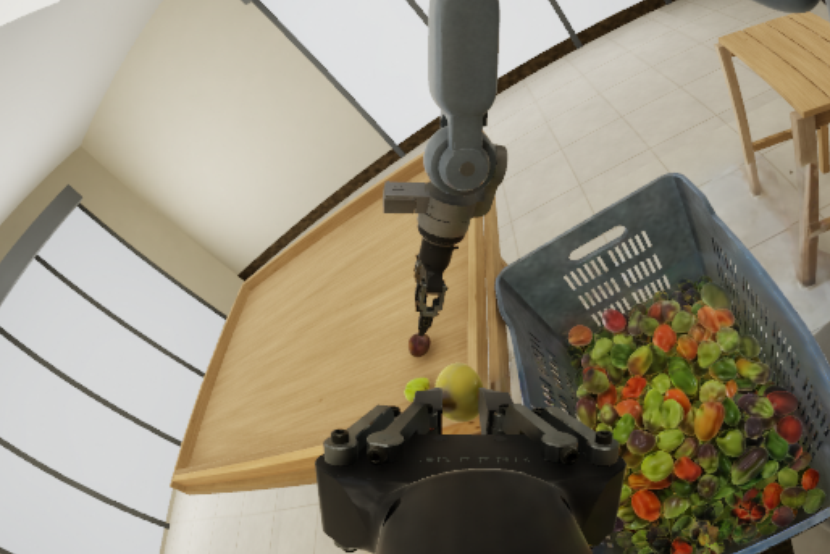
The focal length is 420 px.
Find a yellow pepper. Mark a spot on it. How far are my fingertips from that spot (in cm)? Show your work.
Where the fingertips would meet: at (459, 391), depth ≈ 23.1 cm
Yellow pepper: at (465, 385), depth ≈ 21.5 cm
Ahead = object depth - fingertip depth = 21.5 - 23.1 = -1.6 cm
Right of the fingertips ≈ 0.3 cm
Down from the fingertips ≈ -0.7 cm
Straight-line distance = sqrt(ahead^2 + right^2 + down^2) = sqrt((-1.6)^2 + 0.3^2 + (-0.7)^2) = 1.8 cm
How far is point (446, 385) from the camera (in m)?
0.21
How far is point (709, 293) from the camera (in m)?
0.69
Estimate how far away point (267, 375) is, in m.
1.12
